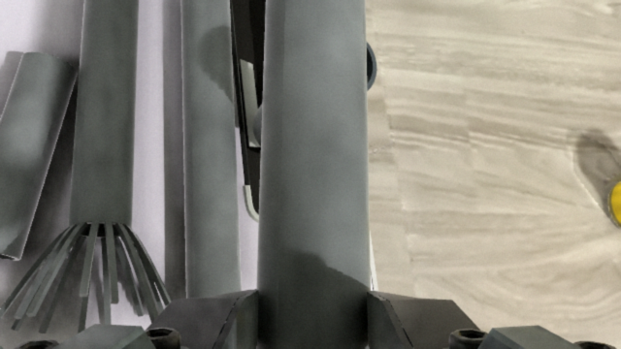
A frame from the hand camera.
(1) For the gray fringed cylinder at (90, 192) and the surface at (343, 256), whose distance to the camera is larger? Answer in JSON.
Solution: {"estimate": "gray fringed cylinder at (90, 192)"}
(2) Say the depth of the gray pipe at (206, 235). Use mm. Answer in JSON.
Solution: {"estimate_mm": 225}
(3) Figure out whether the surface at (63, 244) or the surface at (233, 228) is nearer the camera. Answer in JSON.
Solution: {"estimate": "surface at (63, 244)"}
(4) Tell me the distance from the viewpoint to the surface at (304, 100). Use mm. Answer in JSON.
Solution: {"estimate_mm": 133}
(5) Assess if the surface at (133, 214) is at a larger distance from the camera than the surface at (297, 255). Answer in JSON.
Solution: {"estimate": true}
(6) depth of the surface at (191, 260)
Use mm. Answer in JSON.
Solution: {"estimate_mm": 225}
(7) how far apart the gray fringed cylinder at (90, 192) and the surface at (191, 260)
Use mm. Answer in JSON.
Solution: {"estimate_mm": 47}
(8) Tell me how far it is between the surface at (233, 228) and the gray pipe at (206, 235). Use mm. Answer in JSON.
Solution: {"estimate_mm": 12}
